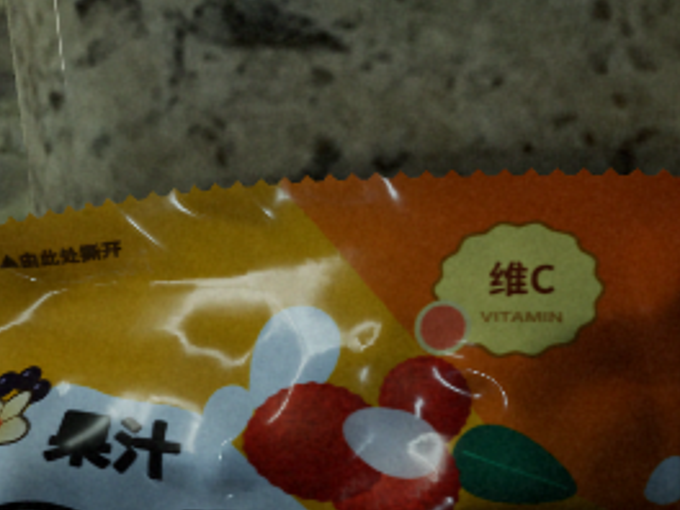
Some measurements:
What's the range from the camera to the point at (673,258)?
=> around 0.190 m
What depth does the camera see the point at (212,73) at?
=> around 0.220 m
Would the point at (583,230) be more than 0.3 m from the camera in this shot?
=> no
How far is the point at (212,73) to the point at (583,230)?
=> around 0.054 m
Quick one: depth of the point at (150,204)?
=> around 0.205 m
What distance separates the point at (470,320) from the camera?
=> around 0.191 m
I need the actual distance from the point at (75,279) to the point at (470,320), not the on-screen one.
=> around 0.052 m
